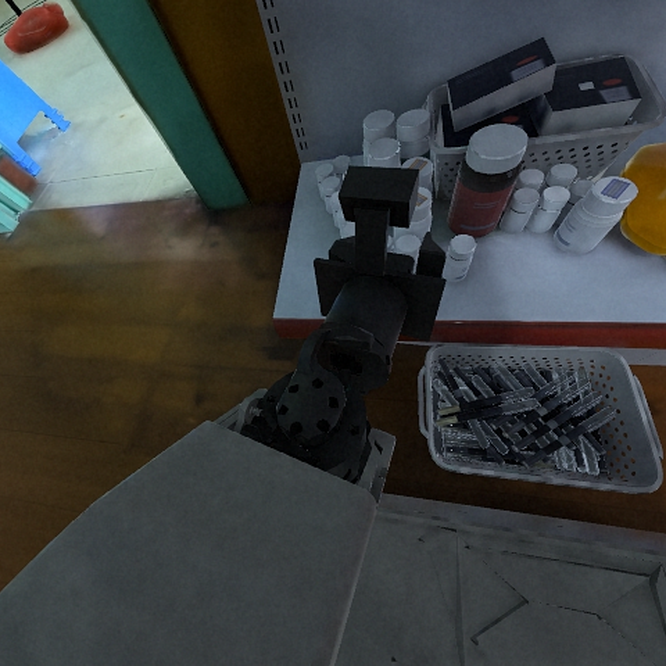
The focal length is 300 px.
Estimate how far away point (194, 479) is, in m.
0.113
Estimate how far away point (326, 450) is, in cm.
14.9
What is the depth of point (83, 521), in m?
0.096
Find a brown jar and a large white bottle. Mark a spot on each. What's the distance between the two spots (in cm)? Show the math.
Brown jar: pixel (469, 208), depth ≈ 37.6 cm
Large white bottle: pixel (586, 236), depth ≈ 34.7 cm
Gap across the image ≈ 12.9 cm
Depth gap = 37.6 - 34.7 = 2.9 cm
Distance = √(gap across the image² + depth gap²) = √(12.9² + 2.9²) = 13.2 cm
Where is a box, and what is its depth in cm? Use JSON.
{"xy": [509, 82], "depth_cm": 35.3}
